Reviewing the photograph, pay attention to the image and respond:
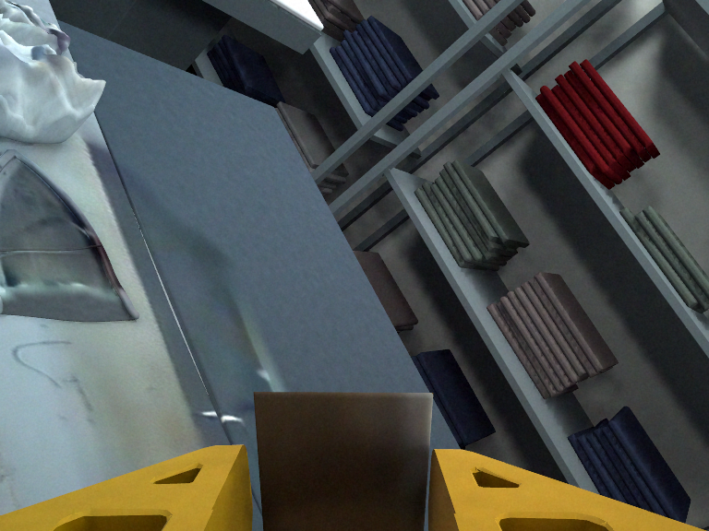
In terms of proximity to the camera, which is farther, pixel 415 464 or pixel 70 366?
pixel 70 366

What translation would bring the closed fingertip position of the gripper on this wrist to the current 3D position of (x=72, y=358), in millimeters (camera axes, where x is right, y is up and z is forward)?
(-261, -55, 497)

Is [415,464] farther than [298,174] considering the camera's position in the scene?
No

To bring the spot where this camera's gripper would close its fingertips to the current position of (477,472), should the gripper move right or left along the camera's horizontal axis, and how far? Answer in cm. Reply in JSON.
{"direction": "right", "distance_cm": 1.7}

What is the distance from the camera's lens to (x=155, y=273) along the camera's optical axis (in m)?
0.737

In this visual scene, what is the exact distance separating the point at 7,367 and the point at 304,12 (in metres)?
1.592

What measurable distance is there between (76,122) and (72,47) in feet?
0.795

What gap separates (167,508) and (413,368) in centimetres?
104.0

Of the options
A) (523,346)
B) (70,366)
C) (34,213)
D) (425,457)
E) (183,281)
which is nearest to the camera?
(425,457)

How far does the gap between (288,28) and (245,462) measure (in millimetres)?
1937

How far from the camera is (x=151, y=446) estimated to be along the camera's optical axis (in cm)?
59.4

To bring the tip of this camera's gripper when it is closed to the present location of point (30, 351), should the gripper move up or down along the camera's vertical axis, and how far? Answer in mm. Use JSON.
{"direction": "down", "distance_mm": 45}

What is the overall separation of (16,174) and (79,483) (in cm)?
33.8

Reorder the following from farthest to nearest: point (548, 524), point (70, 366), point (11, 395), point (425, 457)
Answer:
1. point (70, 366)
2. point (11, 395)
3. point (425, 457)
4. point (548, 524)

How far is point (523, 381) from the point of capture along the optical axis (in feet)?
6.313

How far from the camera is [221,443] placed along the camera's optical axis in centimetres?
65.9

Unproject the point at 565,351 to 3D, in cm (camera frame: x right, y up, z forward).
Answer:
(63.8, -26.1, 190.2)

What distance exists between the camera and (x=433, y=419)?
40.71 inches

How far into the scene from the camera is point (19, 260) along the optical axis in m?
0.604

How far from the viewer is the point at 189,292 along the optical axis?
77.1 cm

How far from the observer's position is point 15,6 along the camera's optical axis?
0.769 metres

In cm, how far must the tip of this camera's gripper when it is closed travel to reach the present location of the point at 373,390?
87.6

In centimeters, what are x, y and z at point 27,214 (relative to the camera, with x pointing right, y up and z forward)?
(-33.5, 5.2, 64.4)

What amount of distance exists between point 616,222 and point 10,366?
159.7 cm

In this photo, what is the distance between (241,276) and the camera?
2.857 ft

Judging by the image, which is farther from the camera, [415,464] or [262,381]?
[262,381]

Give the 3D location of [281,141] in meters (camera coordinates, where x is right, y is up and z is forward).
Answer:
(-0.144, 0.243, 1.230)
